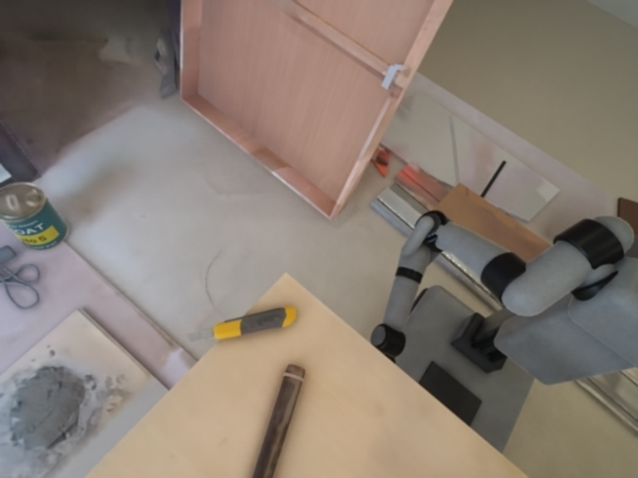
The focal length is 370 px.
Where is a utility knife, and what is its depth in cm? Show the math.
Pixel: (253, 323)
Edges: (188, 339), (296, 313)
Size in pixels = sqrt((296 - 188)^2 + (339 - 313)^2) = 111 px
Actual size ≈ 17.5 cm
Depth = focal length * actual size / size in pixels = 370 * 17.5 / 111 = 58.3 cm
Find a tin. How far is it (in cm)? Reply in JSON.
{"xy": [21, 213], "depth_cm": 125.8}
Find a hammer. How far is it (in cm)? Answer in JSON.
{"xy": [273, 453], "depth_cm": 52.4}
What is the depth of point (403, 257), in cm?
90.1
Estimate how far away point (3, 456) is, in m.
1.091
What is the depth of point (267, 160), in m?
1.806
